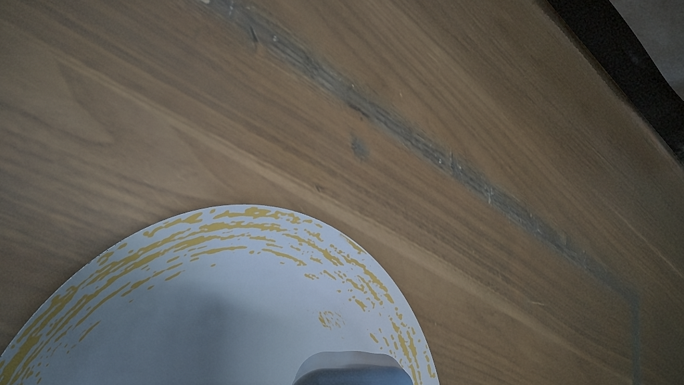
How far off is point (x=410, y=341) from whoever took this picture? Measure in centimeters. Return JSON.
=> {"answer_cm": 34.2}
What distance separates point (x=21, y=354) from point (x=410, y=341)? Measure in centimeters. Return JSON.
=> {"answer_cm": 21.2}
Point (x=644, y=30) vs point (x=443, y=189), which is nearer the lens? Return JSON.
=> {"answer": "point (x=443, y=189)"}
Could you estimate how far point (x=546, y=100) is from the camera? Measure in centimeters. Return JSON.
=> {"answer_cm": 55.9}
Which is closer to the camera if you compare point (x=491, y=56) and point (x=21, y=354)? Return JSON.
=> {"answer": "point (x=21, y=354)"}
